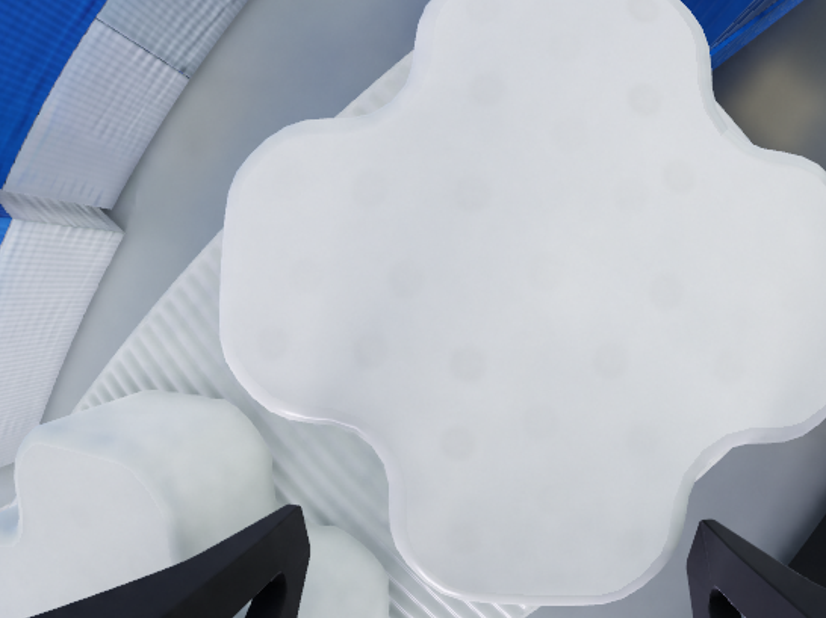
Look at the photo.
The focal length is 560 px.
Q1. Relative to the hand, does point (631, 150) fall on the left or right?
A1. right

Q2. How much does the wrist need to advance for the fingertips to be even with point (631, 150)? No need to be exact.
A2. 2 cm

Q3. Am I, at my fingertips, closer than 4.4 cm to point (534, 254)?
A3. no

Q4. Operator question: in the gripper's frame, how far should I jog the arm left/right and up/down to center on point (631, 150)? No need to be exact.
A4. right by 2 cm / up by 7 cm

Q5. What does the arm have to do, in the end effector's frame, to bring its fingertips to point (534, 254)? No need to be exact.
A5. right by 1 cm / up by 6 cm / forward by 1 cm

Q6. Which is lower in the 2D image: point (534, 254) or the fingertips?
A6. the fingertips

